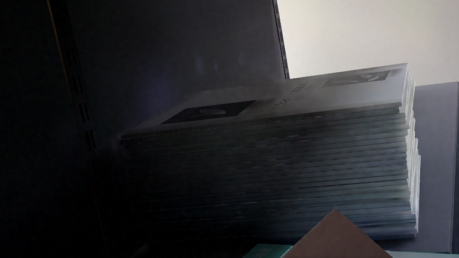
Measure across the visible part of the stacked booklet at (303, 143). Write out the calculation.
True span ≈ 23.9 cm
Edges: (126, 162), (408, 132)
Apparent span = √((408 - 126)² + (162 - 132)²) = 284 px
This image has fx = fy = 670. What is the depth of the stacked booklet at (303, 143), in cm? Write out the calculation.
Depth = focal length · true span / apparent span = 670 · 23.9 / 284 = 56.4 cm
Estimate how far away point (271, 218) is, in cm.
56.8
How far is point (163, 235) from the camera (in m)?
0.61
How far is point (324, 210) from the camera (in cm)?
55.3
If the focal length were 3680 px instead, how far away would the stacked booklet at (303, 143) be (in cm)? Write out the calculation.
Depth = focal length · true span / apparent span = 3680 · 23.9 / 284 = 309.7 cm
